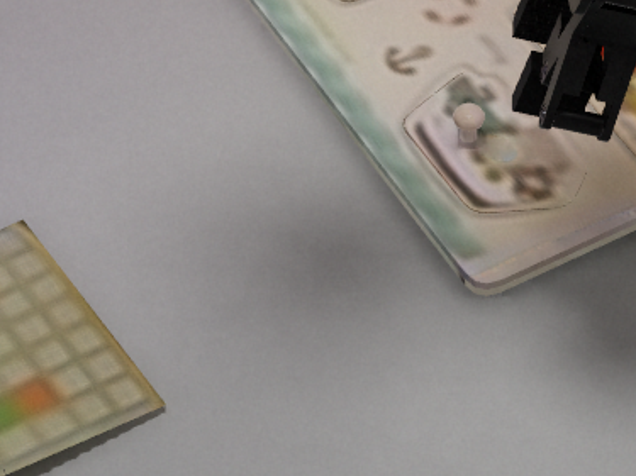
Which sits further from the lens, the spot at 548,158 or the spot at 613,88? -> The spot at 548,158 is further.
Tell me how far into the scene the spot at 548,248 sits, measured from the camera. -> I'd estimate 63.4 cm.
Quick one: depth of the spot at 474,222? -> Looks like 64.2 cm.
